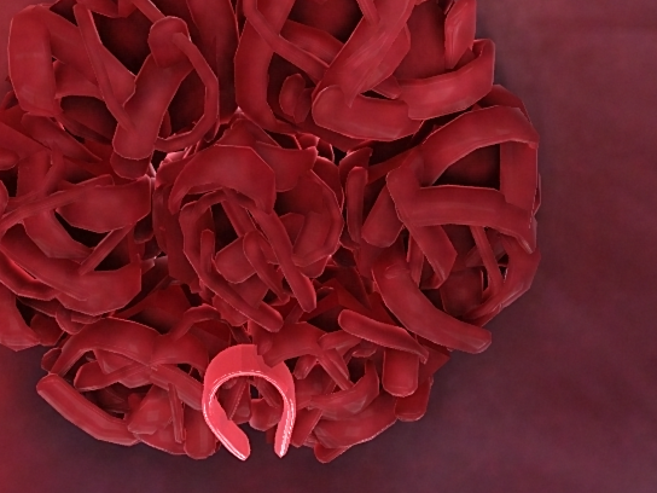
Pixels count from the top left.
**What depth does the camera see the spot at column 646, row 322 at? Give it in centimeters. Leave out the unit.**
14.2

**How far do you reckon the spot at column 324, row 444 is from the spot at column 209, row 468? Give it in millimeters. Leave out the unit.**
44

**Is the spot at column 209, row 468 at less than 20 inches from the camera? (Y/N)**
Y

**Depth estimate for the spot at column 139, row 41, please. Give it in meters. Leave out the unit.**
0.139

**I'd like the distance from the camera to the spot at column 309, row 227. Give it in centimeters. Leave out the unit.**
15.1

